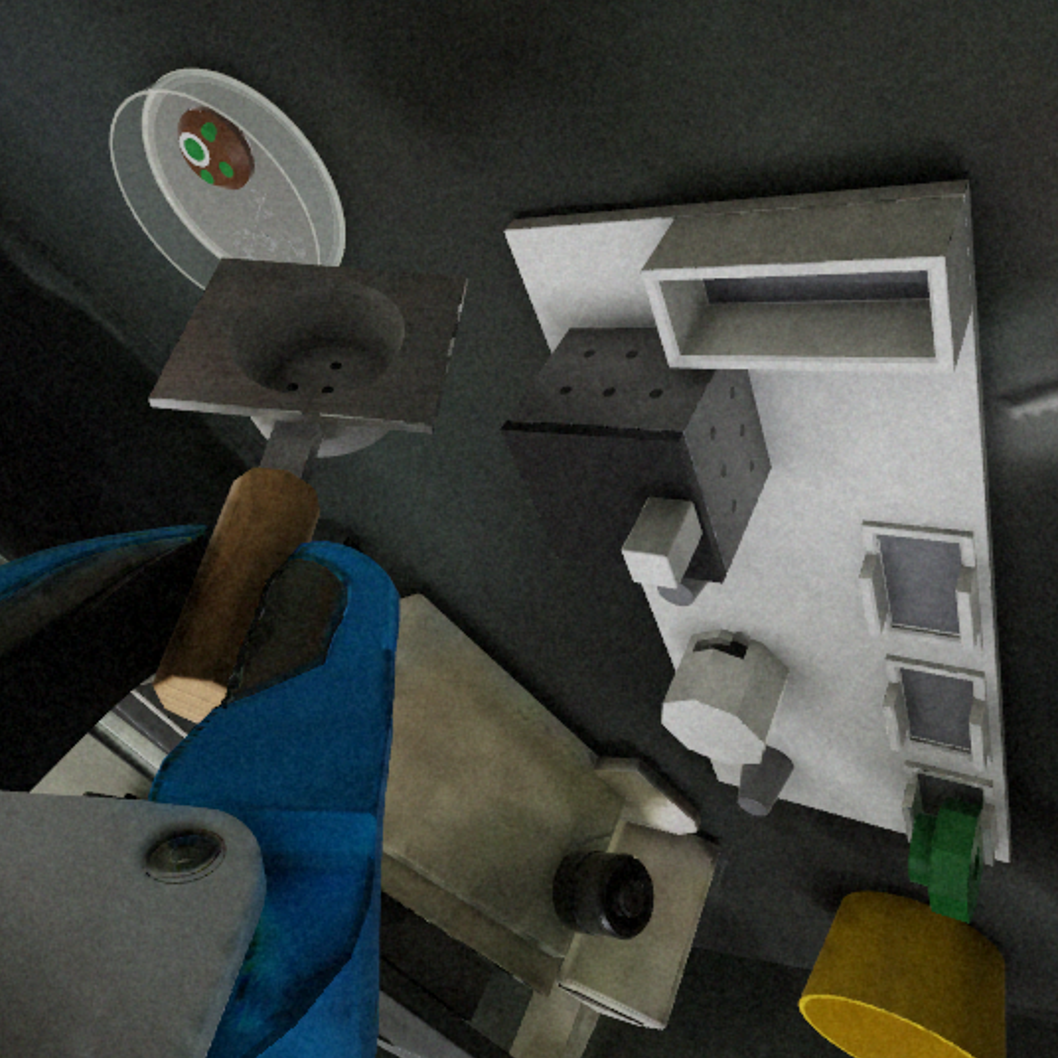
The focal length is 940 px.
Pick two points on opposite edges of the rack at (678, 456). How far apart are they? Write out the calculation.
True size ~ 13.4 cm
Edge pixels: (555, 549), (990, 522)
Apparent size = sqrt((990 - 555)**2 + (549 - 522)**2) = 436 px
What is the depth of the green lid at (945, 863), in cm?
36.0
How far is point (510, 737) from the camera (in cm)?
52.2
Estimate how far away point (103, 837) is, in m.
0.091
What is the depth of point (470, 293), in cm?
33.8
